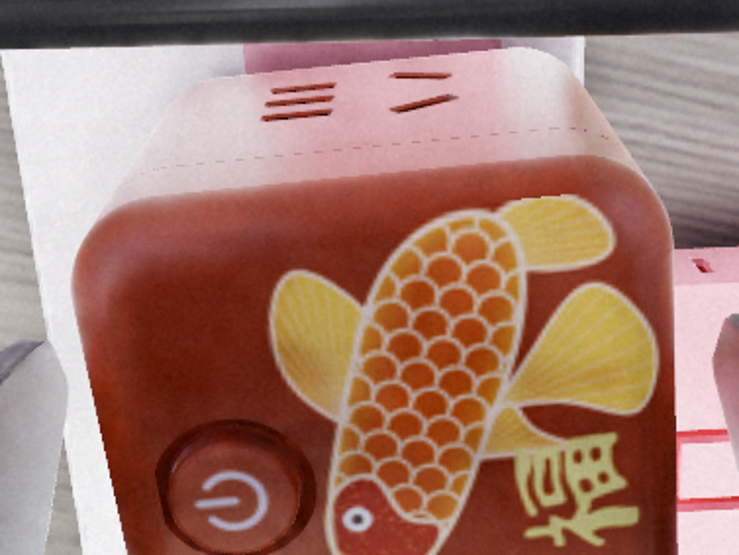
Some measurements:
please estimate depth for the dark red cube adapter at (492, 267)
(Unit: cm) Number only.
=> 11.0
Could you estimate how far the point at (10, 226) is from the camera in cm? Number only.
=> 20.3
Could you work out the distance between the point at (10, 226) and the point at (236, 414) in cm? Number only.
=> 10.2
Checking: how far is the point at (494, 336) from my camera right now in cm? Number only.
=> 11.3
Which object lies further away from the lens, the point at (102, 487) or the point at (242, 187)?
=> point at (102, 487)
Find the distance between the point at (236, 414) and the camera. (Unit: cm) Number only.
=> 11.6
